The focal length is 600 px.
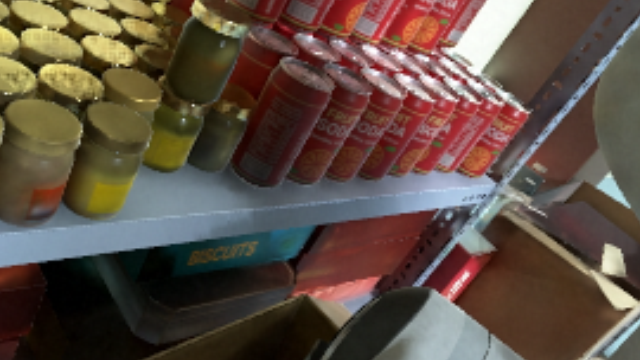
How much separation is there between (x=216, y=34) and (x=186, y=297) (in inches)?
11.42

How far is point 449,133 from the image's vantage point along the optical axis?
77.2 cm

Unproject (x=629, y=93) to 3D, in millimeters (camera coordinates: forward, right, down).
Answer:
(312, 139, -41)

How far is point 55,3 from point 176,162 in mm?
187

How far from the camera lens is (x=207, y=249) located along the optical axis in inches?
24.97

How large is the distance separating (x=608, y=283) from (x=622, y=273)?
3.4 cm

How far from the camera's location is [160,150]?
19.69 inches

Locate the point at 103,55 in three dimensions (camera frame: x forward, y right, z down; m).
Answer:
(0.473, -0.184, -0.104)

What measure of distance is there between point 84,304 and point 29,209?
268mm

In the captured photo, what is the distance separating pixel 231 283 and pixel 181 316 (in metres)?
0.084

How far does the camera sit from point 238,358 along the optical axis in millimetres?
631

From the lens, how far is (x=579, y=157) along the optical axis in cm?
129.5

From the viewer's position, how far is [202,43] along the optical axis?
461 mm

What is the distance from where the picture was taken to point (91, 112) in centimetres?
39.6

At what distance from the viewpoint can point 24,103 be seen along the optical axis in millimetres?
365

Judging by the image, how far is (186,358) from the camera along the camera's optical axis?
1.769ft

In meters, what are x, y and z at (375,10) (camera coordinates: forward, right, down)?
(0.703, 0.054, -0.193)
